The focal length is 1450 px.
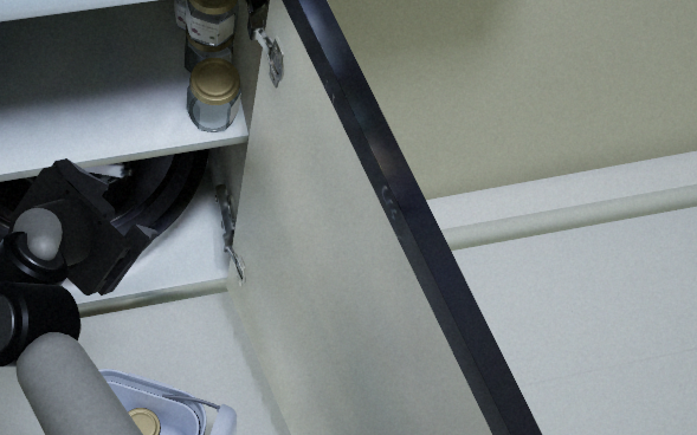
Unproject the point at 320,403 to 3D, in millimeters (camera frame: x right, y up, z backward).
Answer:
(-29, -191, -1485)

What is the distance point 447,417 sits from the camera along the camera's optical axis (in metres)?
1.089

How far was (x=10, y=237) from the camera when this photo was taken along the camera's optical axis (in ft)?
3.741

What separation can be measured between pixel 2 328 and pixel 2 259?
0.072 meters

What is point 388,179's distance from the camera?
40.56 inches

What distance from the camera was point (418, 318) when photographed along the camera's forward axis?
1.073 metres

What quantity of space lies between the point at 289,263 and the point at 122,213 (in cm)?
38.4

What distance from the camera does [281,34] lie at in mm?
1155

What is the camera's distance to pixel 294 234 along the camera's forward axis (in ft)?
4.402

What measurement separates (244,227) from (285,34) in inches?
16.81

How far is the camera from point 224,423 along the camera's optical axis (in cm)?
160.7

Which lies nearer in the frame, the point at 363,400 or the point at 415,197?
the point at 415,197

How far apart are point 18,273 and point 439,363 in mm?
334

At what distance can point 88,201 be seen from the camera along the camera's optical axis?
4.075 ft

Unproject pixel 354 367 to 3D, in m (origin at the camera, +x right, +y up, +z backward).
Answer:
(0.005, -0.134, -1.301)

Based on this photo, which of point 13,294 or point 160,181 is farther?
point 160,181

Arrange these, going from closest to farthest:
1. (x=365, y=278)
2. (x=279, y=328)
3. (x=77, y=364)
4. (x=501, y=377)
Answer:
(x=501, y=377) < (x=77, y=364) < (x=365, y=278) < (x=279, y=328)
